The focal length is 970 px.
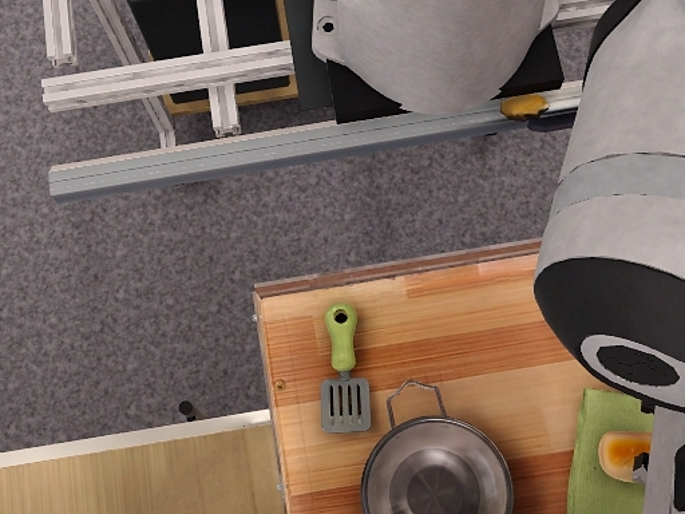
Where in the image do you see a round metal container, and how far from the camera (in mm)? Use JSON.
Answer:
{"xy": [444, 462], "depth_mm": 658}

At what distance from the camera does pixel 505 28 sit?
65.5cm

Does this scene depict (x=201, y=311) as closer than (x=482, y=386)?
No

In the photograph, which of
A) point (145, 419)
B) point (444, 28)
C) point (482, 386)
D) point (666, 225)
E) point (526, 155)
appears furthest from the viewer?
point (526, 155)

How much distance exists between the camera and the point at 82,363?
1.298 m

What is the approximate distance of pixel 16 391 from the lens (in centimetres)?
129.0

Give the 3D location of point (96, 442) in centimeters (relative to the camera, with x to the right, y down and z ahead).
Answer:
(-19.9, 15.0, 78.7)

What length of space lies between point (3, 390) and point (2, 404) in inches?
0.77

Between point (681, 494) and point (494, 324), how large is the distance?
0.815ft

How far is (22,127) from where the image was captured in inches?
55.03

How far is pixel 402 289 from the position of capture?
695 mm

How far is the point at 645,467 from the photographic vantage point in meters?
0.569

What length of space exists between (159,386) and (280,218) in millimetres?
280

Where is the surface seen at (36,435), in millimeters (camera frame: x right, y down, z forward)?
(-402, 235, 1273)

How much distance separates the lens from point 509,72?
70.8cm

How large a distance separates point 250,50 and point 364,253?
60.5 cm

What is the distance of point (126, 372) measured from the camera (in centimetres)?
129.3

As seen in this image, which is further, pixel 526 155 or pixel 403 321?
pixel 526 155
